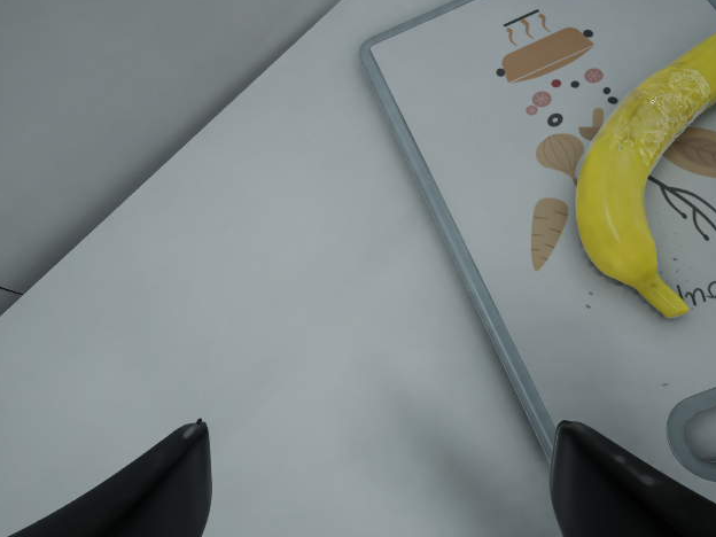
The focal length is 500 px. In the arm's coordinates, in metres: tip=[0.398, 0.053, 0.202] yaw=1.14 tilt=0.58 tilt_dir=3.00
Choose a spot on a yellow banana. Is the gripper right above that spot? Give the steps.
Yellow banana: pixel (676, 106)
Where the gripper would land: (430, 438)
Gap right in the image ≈ 0.142 m
Gap up in the image ≈ 0.168 m
Image right, in the arm's axes = (cos(yaw), sin(yaw)) = (cos(1.14), sin(1.14)) = (0.418, 0.909)
Image up, in the arm's axes = (-sin(yaw), cos(yaw)) = (-0.909, 0.418)
Move = gap right * image right + gap up * image up = 0.142 * (0.418, 0.909) + 0.168 * (-0.909, 0.418) = (-0.093, 0.199) m
New position = tip + move = (0.398, 0.053) + (-0.093, 0.199) = (0.305, 0.252) m
Length of the move = sqrt((-0.093)^2 + 0.199^2) = 0.220 m
Lined up (within 0.02 m)? 0.220 >= 0.02, so no
